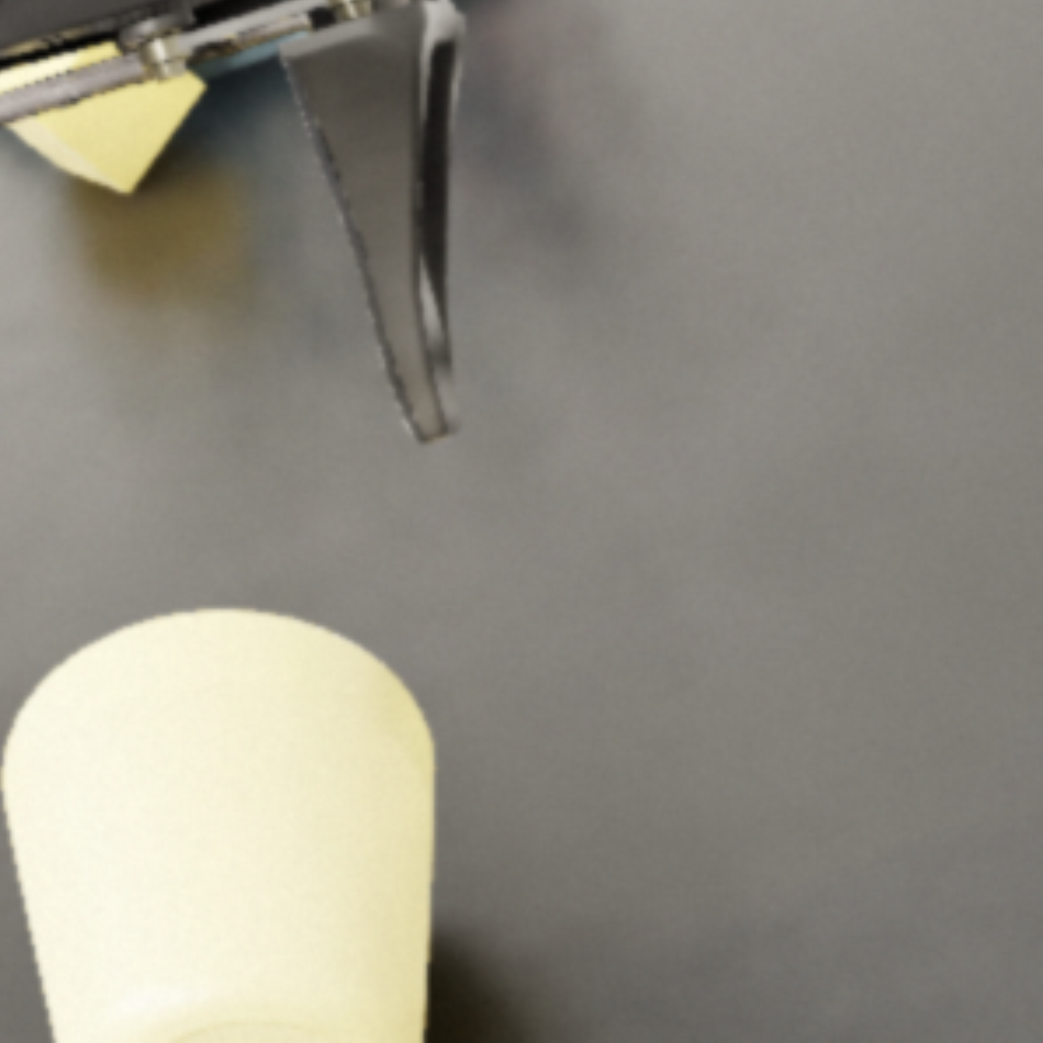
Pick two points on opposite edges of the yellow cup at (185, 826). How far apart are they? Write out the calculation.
Physical size ≈ 7.2 cm
Opposite edges: (11, 826), (433, 826)
Size in the image = 433 - 11 = 422 px
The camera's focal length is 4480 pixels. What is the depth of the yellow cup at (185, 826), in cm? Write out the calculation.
Depth = focal length * physical size / size in the image = 4480 * 7.2 / 422 = 76.4 cm
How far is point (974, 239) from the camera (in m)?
0.916
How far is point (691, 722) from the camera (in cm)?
81.3
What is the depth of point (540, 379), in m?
0.936
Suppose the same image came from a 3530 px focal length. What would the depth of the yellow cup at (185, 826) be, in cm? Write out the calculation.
Depth = focal length * physical size / size in the image = 3530 * 7.2 / 422 = 60.2 cm
